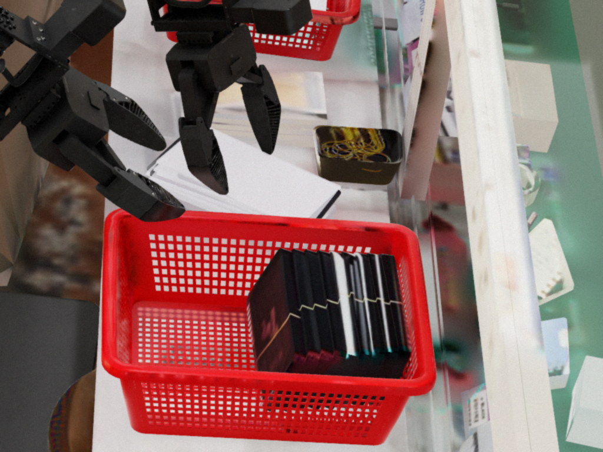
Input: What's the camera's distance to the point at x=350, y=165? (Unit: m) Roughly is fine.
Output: Its depth is about 2.6 m.
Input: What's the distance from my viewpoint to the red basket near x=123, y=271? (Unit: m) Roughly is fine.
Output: It's roughly 2.4 m from the lens.
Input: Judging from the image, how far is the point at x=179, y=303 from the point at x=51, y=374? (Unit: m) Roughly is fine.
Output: approx 0.6 m
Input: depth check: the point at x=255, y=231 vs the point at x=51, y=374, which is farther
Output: The point at x=51, y=374 is the farther one.
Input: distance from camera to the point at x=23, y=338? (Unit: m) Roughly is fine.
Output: Roughly 3.1 m.
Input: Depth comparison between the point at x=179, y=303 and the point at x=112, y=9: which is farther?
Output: That's the point at x=179, y=303.
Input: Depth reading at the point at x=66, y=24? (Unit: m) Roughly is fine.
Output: Somewhere near 2.1 m.
